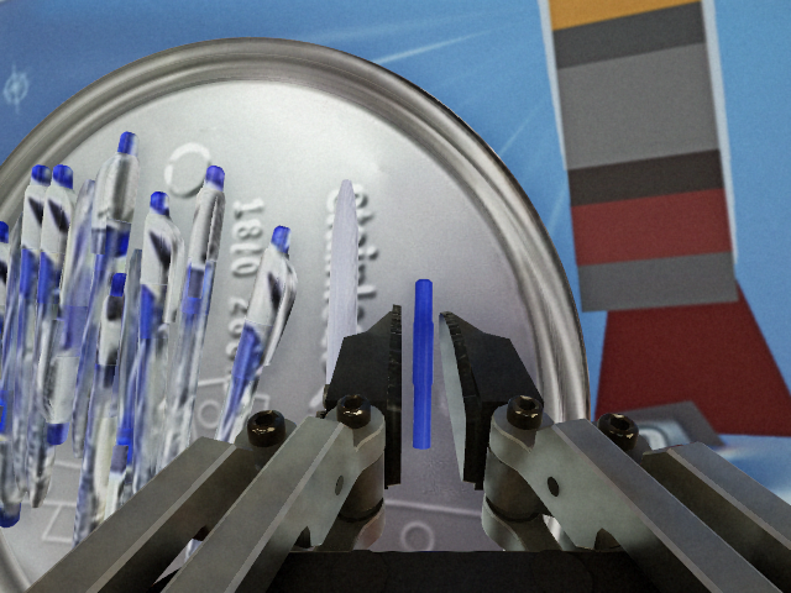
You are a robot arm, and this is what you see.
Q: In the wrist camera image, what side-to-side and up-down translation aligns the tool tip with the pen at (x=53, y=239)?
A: 141 millimeters left and 17 millimeters up in the gripper's own frame.
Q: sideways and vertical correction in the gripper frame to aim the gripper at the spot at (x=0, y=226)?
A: The sideways and vertical offset from the gripper's axis to the spot at (x=0, y=226) is 172 millimeters left and 20 millimeters up.
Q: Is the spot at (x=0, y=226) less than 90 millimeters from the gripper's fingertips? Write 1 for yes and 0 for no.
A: 0
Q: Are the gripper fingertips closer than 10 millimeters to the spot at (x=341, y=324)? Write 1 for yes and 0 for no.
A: 0
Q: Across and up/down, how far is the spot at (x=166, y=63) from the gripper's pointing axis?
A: The alignment correction needed for the spot at (x=166, y=63) in gripper coordinates is 97 millimeters left and 81 millimeters up.
